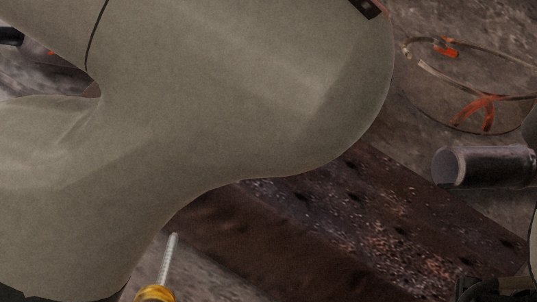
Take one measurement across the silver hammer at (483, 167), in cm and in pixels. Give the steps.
Real size ≈ 3.2 cm
Opposite edges: (483, 145), (484, 188)
Apparent size = √((484 − 483)² + (188 − 145)²) = 43 px
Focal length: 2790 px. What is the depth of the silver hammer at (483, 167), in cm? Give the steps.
Distance = focal length × real size / apparent size = 2790 × 3.2 / 43 = 207.6 cm
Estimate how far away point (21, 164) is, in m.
1.364
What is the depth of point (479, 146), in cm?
206.1
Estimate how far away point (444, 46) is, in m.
2.200
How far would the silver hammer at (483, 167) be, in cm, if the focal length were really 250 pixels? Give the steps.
Distance = focal length × real size / apparent size = 250 × 3.2 / 43 = 18.6 cm
